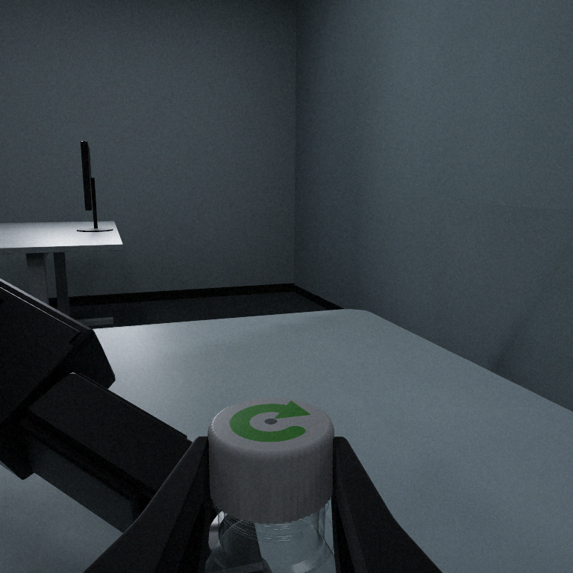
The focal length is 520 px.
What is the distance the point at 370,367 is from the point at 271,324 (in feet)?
1.03

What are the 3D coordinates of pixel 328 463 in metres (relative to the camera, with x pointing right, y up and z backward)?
(0.010, -0.042, -0.122)

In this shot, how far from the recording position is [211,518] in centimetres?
31.8

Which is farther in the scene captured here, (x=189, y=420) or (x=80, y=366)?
(x=189, y=420)

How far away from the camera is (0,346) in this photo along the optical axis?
0.38 meters

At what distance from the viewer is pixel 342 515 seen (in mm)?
106

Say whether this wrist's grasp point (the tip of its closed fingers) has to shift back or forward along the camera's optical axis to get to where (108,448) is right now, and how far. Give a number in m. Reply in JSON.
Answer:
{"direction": "forward", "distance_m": 0.204}

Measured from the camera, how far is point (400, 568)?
3.19 inches

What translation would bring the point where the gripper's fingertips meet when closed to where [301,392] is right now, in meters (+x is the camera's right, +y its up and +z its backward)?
(0.025, -0.111, -0.619)

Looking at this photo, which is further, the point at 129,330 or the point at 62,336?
the point at 129,330

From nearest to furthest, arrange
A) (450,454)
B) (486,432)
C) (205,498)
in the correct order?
(205,498) → (450,454) → (486,432)

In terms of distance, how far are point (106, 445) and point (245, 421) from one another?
24.4 cm

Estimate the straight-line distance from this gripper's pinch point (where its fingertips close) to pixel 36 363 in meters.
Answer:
0.30

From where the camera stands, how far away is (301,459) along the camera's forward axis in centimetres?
11.4

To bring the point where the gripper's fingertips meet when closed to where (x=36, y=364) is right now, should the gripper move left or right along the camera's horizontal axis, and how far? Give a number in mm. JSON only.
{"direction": "left", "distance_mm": 174}

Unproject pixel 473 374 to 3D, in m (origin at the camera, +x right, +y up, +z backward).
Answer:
(0.298, -0.140, -0.824)

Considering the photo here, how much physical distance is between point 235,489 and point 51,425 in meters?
0.27

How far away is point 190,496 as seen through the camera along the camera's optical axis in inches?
4.03

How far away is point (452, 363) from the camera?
0.87m

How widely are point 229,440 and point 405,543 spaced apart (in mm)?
46

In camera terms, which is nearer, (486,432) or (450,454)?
(450,454)

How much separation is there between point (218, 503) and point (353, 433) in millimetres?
529

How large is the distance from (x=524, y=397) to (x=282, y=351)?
0.40 metres

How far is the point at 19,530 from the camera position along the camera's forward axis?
44.7 cm

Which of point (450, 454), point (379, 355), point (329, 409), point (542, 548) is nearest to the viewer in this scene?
point (542, 548)

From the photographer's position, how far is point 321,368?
2.764 ft

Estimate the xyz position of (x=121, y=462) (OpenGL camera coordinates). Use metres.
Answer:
(-0.104, -0.112, -0.328)
